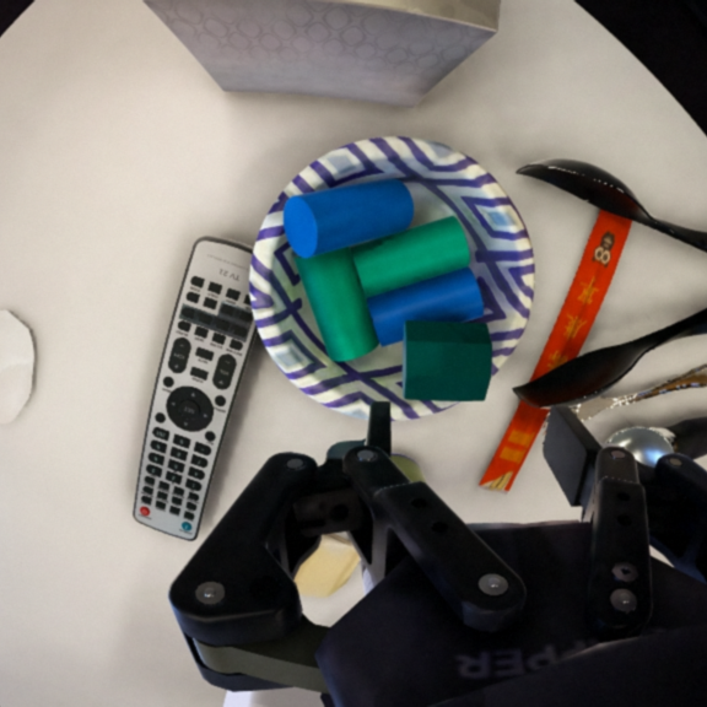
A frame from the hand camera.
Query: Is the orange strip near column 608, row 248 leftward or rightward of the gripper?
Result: right
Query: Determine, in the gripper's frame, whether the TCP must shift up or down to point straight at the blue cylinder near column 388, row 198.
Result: up
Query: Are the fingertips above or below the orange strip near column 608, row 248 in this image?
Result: below
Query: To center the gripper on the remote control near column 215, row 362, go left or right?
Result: left
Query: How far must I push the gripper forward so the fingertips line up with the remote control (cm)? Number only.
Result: 7.6
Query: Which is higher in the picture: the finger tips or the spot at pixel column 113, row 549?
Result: the finger tips
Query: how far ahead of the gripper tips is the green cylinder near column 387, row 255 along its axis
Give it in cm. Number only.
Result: 7.9
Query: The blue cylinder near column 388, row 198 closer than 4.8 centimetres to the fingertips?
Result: no
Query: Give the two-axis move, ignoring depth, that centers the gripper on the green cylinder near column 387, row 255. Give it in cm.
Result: 3.1 to the left, 5.3 up
